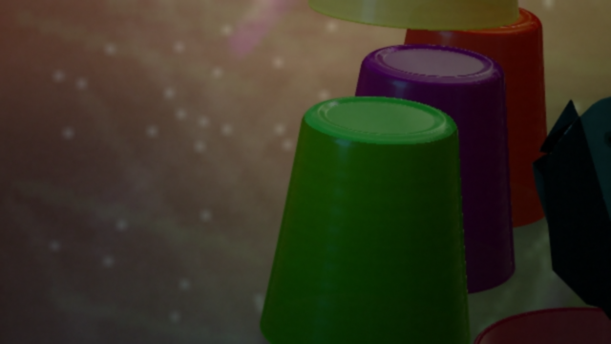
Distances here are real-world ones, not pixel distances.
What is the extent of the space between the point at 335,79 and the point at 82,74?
0.127 m

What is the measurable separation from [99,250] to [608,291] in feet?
1.318

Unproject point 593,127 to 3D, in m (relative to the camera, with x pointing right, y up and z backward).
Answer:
(0.067, 0.010, -0.542)

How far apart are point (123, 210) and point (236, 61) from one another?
24.2 centimetres

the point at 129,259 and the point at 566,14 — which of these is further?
the point at 566,14

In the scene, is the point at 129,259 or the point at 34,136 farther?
the point at 34,136

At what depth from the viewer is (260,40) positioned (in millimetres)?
1240

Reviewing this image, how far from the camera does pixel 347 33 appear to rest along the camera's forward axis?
4.147 feet

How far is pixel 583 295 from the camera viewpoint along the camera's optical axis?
21.92 inches

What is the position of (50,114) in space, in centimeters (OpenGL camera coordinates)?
(-11.9, 2.7, -109.3)

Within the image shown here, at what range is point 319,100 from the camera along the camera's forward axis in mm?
1140

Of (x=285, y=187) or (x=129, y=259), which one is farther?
(x=285, y=187)

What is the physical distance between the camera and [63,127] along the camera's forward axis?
42.32 inches

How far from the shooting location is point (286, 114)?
1.116 meters

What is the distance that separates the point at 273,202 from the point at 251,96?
0.155m

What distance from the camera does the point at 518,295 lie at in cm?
90.5

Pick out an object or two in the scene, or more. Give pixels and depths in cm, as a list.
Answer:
- green plastic cup (389, 247): 81.4 cm

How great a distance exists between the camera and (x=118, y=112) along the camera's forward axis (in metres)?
1.103
